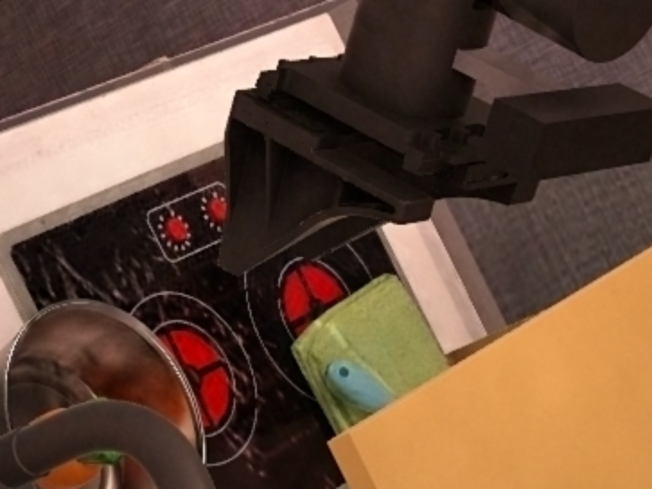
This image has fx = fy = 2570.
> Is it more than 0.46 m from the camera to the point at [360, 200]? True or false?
True
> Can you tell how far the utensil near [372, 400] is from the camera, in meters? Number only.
1.35
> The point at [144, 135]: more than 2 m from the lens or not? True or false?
False
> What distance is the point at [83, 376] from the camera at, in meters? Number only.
1.22
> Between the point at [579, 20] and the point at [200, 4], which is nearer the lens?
point at [579, 20]
